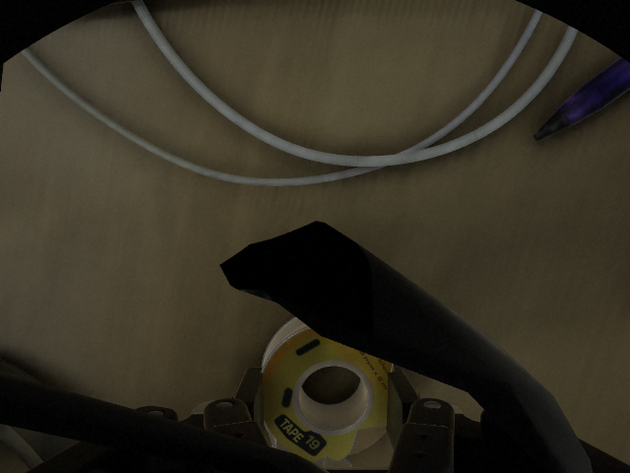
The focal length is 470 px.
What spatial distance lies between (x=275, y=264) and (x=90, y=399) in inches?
1.28

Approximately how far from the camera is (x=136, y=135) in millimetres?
171

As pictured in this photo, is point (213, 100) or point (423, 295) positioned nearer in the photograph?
point (423, 295)

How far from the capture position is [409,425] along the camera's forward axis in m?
0.112

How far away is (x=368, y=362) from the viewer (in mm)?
169

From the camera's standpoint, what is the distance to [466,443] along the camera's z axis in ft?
0.412

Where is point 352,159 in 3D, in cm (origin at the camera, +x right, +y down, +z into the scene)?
(1.4, -2.8, 16.9)

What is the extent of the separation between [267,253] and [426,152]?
16.1 cm

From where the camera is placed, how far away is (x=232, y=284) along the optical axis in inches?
0.70

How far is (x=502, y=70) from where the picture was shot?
0.170m

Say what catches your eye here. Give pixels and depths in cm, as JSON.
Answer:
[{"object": "thin white cable", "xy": [48, 72], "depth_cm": 16.6}, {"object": "white charging cable", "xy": [183, 73], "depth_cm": 16.7}, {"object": "purple pen", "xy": [600, 91], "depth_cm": 16.4}]

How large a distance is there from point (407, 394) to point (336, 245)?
0.142 metres

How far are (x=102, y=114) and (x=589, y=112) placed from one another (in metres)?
0.173

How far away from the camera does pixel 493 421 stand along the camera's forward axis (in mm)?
124

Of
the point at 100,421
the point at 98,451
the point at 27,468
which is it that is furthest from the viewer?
the point at 27,468

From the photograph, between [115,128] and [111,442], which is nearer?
[111,442]

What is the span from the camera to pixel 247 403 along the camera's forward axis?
143mm

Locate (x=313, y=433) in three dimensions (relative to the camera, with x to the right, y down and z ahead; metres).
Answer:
(-0.001, 0.072, 0.173)
